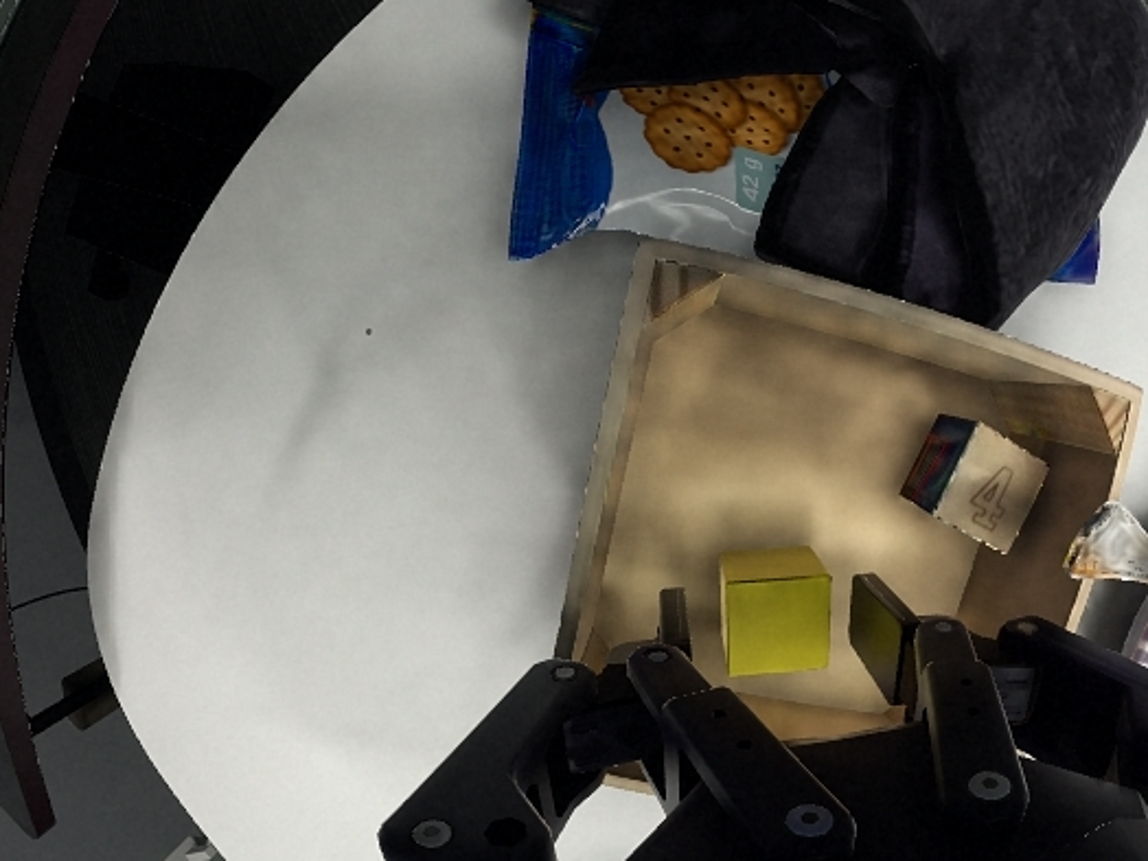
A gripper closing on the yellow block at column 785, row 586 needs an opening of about 3.0 cm.
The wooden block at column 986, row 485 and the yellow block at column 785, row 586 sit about 6.4 cm from each other.
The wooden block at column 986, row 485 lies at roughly 15.1 cm from the camera.
